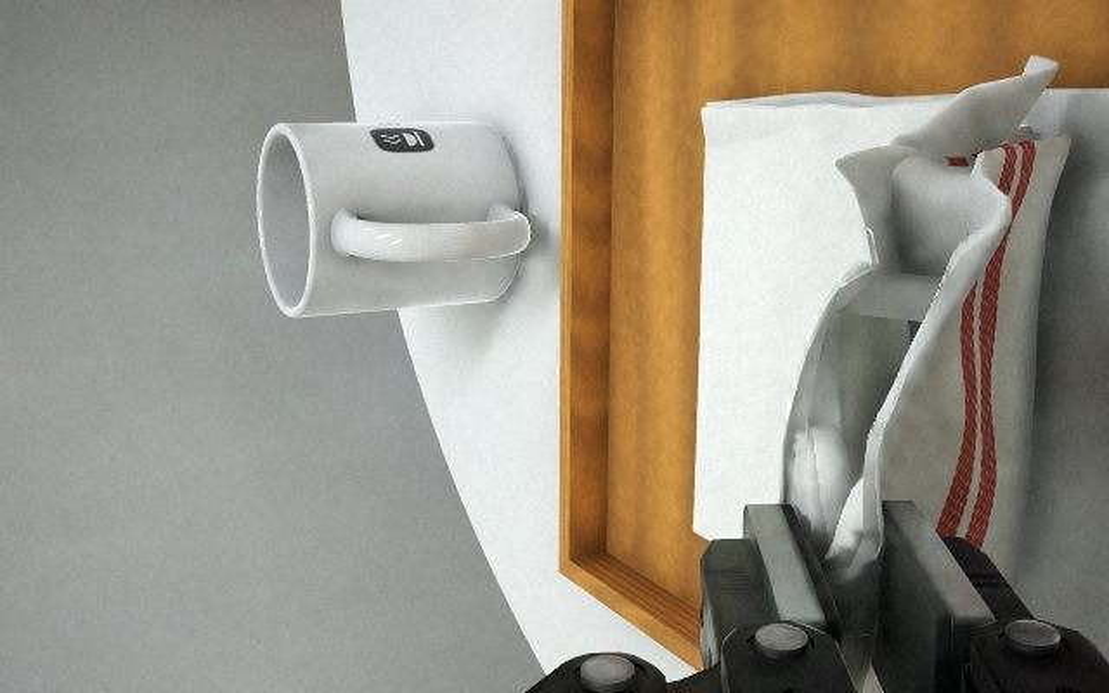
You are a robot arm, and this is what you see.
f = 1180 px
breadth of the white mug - 7.9cm
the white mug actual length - 12.3cm
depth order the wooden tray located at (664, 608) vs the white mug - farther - The white mug
